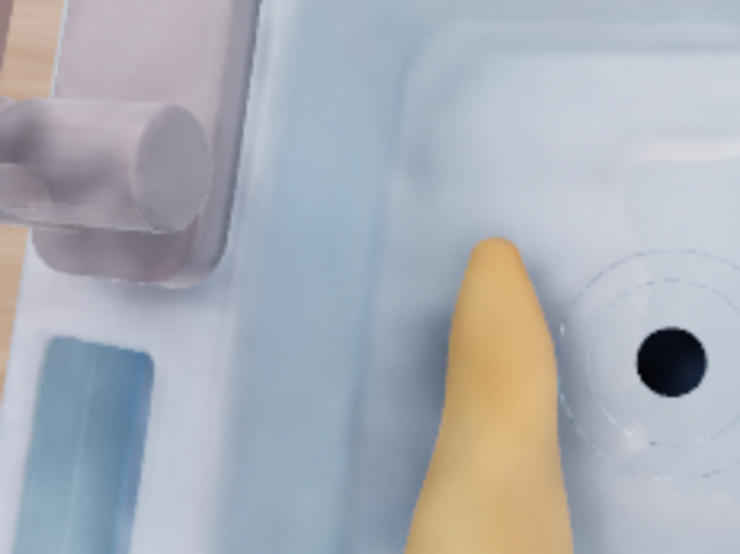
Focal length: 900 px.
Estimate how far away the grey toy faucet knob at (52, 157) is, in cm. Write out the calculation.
True size ≈ 2.3 cm
Edges: (47, 220), (58, 99)
Apparent size = √((58 − 47)² + (220 − 99)²) = 121 px
Depth = focal length × true size / apparent size = 900 × 2.3 / 121 = 17.1 cm
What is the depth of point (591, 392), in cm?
24.4
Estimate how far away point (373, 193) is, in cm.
26.2
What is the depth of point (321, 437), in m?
0.24
